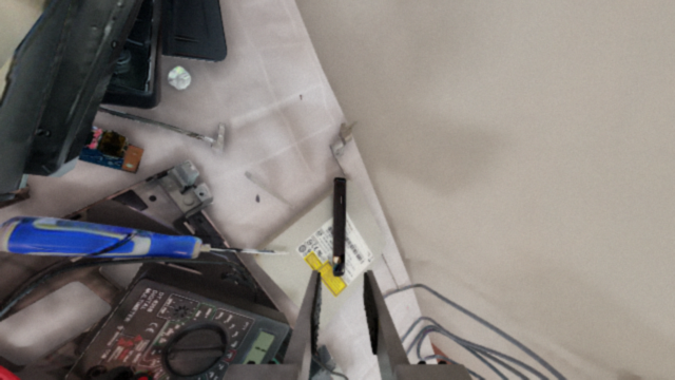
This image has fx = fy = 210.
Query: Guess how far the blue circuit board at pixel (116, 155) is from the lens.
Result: Approximately 14.2 centimetres
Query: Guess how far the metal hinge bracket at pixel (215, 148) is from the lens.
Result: Approximately 16.7 centimetres
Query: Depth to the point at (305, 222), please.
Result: Approximately 21.1 centimetres
